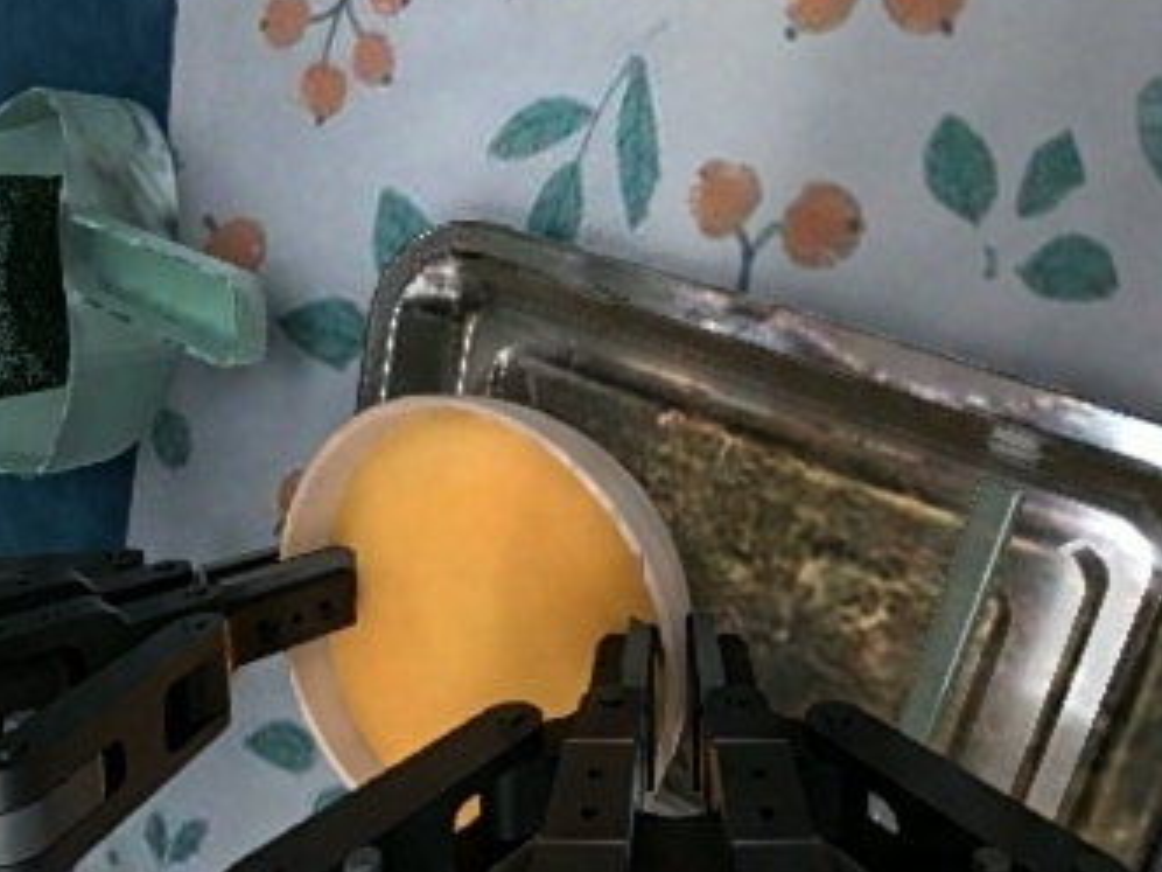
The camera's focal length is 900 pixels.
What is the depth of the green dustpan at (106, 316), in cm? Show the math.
True size ≈ 13.8 cm
Edge pixels: (103, 461), (111, 98)
Size in pixels = √((111 − 103)² + (461 − 98)²) = 363 px
Distance from the camera = focal length × true size ÷ size in pixels = 900 × 13.8 ÷ 363 = 34.2 cm
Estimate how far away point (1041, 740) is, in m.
0.233
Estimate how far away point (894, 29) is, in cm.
23.2
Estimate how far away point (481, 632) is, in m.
0.232
